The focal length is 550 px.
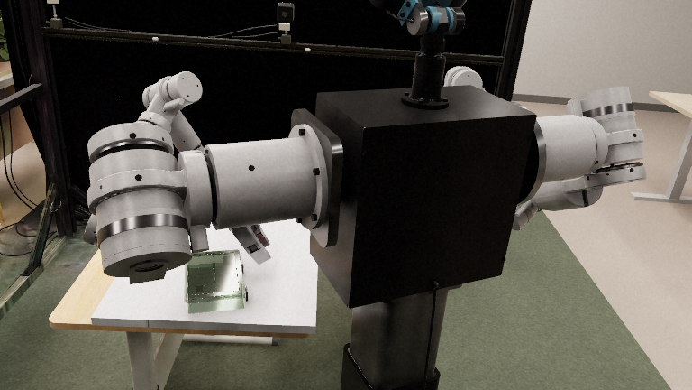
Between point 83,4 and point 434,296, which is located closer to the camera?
point 434,296

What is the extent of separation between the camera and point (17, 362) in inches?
79.50

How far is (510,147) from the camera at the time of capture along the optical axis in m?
0.82

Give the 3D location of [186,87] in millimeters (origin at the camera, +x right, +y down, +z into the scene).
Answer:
(-326, -221, 1137)

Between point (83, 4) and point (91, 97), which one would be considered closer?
point (83, 4)

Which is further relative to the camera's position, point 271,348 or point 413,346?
point 271,348

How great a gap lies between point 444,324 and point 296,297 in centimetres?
123.4

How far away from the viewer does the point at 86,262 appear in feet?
8.63

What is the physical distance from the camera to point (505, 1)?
98.08 inches

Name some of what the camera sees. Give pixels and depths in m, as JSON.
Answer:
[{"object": "grey green compartment box", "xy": [213, 282], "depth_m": 1.302}]

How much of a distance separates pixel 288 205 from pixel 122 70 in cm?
216.8

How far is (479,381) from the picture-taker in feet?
6.92

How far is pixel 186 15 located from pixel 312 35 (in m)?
0.56

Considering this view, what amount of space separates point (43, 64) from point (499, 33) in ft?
6.62

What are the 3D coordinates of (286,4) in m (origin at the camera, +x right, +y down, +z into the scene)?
(-0.252, -0.800, 2.328)

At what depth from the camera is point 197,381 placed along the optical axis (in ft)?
6.57

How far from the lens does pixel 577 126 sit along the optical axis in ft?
3.07

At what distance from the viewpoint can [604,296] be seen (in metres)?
2.70
